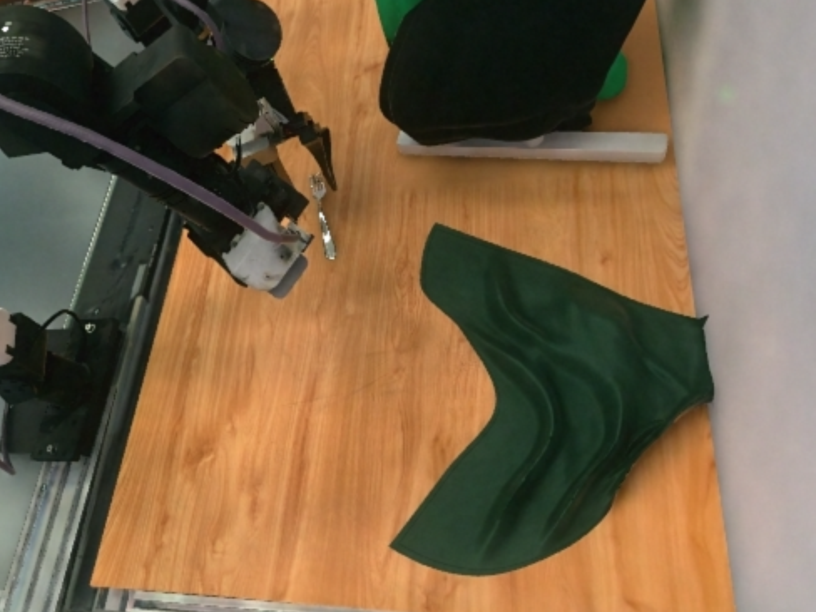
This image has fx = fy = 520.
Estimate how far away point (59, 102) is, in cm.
32.5
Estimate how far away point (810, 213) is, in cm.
31.4
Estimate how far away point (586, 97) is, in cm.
59.2
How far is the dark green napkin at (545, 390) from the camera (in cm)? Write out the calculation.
Physical size ≈ 35.0 cm
Edges: (482, 576), (584, 277)
Size in the image = sqrt((584 - 482)^2 + (576 - 277)^2) = 316 px
Distance from the camera = focal length * physical size / size in the image = 520 * 35.0 / 316 = 57.6 cm
